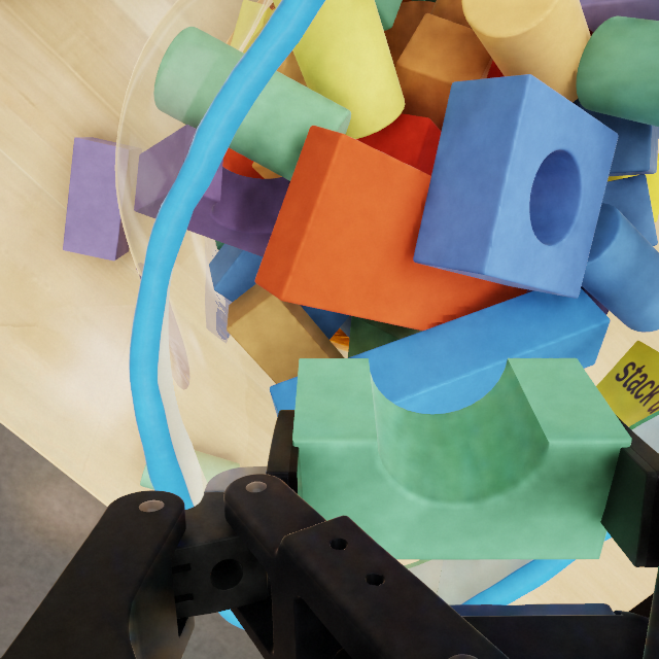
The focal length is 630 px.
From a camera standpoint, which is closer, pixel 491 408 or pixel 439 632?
pixel 439 632

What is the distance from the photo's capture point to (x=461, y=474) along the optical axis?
0.504 ft

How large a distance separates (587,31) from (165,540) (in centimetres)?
26.9

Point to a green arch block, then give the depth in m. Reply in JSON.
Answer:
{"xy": [415, 495], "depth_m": 0.144}

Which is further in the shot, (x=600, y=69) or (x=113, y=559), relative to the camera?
(x=600, y=69)

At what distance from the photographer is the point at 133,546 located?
0.329 ft

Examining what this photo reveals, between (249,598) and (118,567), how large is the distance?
3.1 centimetres

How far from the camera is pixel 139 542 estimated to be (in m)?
0.101

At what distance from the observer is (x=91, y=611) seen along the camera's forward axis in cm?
8.6

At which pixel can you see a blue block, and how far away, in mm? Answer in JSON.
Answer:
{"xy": [482, 214], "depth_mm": 239}

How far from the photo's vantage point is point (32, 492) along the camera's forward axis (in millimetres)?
1643

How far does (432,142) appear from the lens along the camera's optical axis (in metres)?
0.297

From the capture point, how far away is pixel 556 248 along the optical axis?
265 mm

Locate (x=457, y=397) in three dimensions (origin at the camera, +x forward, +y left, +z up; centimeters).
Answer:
(28.7, -5.8, -3.1)

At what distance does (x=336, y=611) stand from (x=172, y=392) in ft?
0.577

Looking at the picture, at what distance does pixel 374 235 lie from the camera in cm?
25.4

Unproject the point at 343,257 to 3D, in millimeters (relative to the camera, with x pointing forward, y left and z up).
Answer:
(249, -5, 28)

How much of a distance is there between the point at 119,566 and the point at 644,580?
1.994 ft
